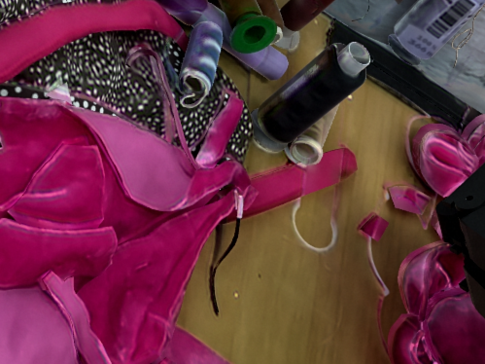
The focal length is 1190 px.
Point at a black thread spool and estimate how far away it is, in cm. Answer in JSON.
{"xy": [328, 82], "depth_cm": 48.4}
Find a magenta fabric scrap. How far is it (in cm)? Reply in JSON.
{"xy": [87, 257], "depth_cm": 40.4}
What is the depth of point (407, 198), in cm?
54.9
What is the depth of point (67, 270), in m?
0.403
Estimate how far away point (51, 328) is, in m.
0.395
